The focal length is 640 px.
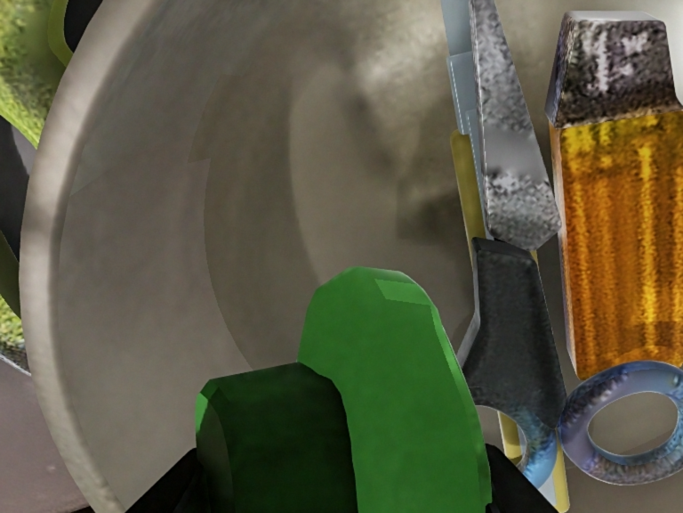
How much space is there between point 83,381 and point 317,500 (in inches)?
1.79

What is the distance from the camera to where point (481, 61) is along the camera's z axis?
4.37 inches

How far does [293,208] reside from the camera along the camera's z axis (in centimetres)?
14.4

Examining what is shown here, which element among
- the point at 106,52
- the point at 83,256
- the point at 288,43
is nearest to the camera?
the point at 106,52

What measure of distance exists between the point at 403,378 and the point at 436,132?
72 millimetres

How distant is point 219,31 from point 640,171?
83 mm

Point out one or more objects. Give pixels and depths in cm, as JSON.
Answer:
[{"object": "scissors", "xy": [503, 336], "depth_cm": 12.9}]

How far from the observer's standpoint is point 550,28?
0.126 metres

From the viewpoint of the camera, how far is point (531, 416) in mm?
136

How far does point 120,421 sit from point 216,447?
1.59 inches

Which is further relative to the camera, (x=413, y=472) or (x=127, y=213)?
(x=127, y=213)

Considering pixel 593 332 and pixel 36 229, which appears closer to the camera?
pixel 36 229

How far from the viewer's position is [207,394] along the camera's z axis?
0.084m

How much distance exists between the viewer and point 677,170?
0.125m

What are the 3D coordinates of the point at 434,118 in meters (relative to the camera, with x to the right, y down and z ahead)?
(0.019, -0.029, 0.135)

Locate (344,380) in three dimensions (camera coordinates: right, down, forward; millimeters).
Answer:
(0, 16, 83)

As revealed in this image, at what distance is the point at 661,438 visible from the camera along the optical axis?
0.163m

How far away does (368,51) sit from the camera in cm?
12.8
